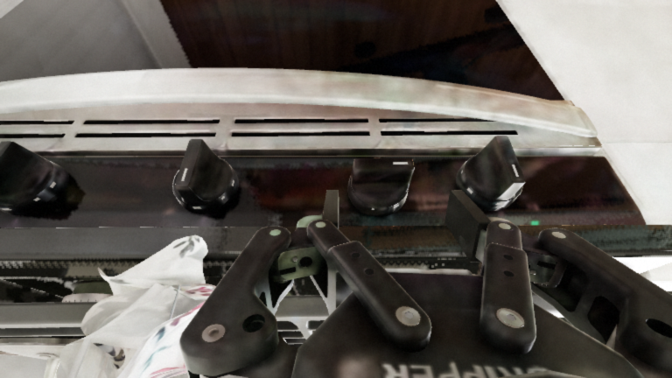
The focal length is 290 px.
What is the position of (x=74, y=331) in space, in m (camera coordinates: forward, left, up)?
(0.256, 0.234, -0.127)

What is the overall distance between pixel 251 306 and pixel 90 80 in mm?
299

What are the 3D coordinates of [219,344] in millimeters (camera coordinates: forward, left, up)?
(70, 29, -38)

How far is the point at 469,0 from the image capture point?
1.521ft

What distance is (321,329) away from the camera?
77 millimetres

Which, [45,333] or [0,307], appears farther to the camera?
[45,333]

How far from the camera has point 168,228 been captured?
0.739 ft

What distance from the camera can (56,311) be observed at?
20.0cm

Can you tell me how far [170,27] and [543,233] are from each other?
0.50 m

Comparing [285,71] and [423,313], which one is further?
[285,71]

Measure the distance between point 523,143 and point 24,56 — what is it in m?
0.61

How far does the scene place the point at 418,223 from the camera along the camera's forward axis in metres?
0.24

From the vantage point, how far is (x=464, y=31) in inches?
16.13

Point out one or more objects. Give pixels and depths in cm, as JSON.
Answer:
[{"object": "stove knob", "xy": [367, 190], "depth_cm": 23.6}]

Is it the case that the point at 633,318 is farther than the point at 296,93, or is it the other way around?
the point at 296,93

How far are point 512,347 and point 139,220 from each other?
27.1cm

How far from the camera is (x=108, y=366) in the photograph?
0.609 ft

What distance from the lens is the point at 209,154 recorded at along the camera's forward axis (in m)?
0.24
